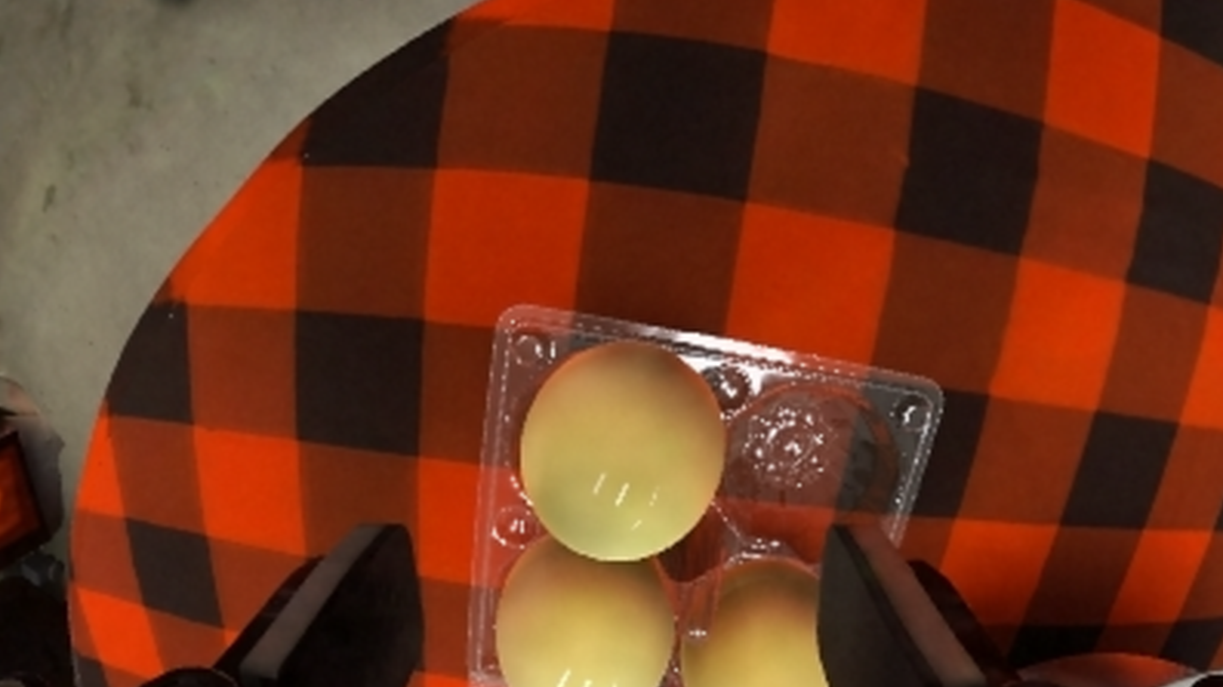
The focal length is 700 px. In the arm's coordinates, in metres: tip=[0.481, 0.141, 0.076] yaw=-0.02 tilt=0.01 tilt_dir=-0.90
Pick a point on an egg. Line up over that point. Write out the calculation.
Egg: at (651, 485)
Going straight down, the gripper lands at: (623, 503)
Offset right in the picture: about 0.005 m
Offset up in the picture: about 0.003 m
Picture right, in the arm's axes = (cos(yaw), sin(yaw)) = (cos(-0.02), sin(-0.02)) = (1.000, -0.020)
Picture up, in the arm's axes = (-sin(yaw), cos(yaw)) = (0.020, 1.000)
Move = offset right * picture right + offset up * picture up = 0.005 * (1.000, -0.020) + 0.003 * (0.020, 1.000) = (0.005, 0.003) m
New position = tip + move = (0.481, 0.141) + (0.005, 0.003) = (0.486, 0.144) m
Distance to move = sqrt(0.005^2 + 0.003^2) = 0.006 m
Already lined up (within 0.02 m)? 0.006 < 0.02, so yes
